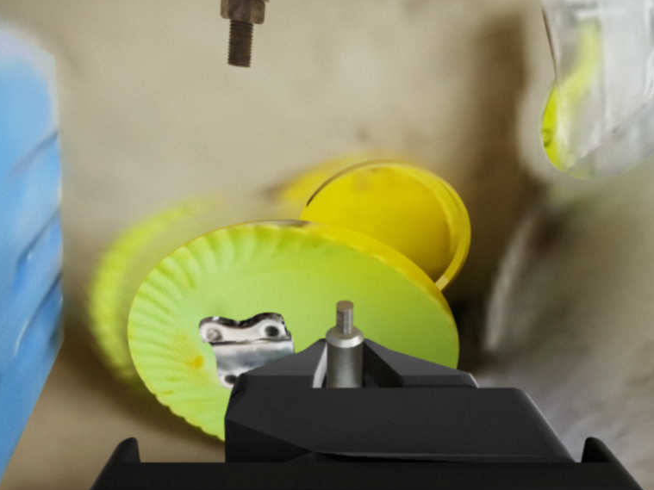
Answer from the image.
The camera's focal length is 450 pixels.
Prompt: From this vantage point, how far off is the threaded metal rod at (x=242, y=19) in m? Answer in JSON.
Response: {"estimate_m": 0.161}

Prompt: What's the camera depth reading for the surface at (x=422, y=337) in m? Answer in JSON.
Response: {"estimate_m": 0.229}

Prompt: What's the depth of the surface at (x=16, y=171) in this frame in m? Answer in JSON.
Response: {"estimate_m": 0.159}

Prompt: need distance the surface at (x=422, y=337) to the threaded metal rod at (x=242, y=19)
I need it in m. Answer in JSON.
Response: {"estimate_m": 0.166}

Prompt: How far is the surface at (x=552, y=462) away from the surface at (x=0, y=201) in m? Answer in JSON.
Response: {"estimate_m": 0.175}

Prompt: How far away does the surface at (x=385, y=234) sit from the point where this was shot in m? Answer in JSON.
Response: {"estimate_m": 0.228}

